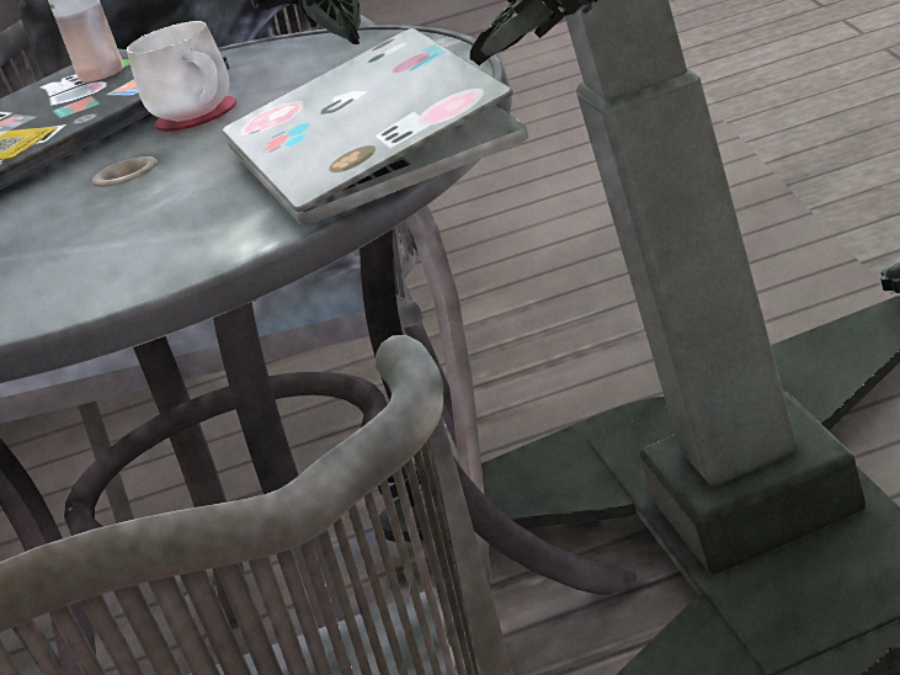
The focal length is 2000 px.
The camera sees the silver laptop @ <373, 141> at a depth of 1.82 m.
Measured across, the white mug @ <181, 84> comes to 0.09 m.
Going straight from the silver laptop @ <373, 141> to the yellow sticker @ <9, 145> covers 0.55 m.
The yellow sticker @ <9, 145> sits 2.13 m from the camera.
